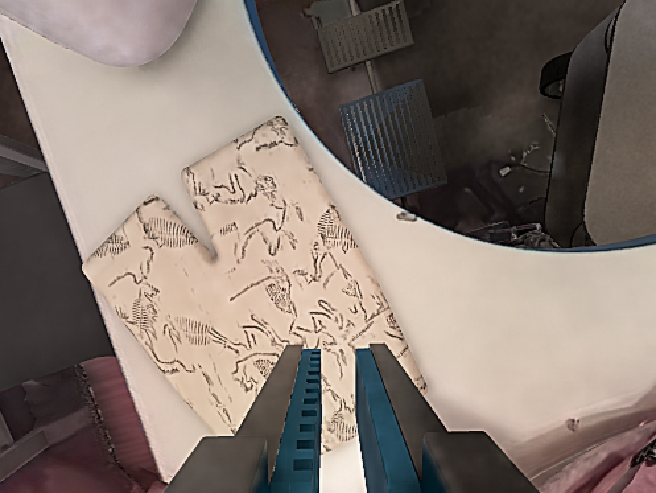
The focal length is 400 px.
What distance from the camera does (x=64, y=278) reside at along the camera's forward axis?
0.66m

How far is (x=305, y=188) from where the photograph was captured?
286 millimetres

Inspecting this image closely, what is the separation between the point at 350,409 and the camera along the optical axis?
11.23 inches

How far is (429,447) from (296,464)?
15 millimetres

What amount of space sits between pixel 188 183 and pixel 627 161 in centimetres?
61.5

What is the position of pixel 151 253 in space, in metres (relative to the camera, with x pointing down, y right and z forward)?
(0.011, -0.131, 0.301)

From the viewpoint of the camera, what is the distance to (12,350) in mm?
673

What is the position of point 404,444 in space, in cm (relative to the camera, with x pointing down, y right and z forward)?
(2.3, 0.9, 4.1)

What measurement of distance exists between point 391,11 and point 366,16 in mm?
58

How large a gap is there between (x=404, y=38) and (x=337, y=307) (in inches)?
35.25

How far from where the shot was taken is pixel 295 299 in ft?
0.94

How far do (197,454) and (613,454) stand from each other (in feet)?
1.03

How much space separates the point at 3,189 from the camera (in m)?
0.67

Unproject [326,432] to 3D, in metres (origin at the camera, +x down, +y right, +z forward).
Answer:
(0.149, -0.001, 0.287)

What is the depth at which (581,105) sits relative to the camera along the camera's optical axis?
73.2cm

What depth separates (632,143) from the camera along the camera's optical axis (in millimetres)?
590

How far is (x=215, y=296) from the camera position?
295mm
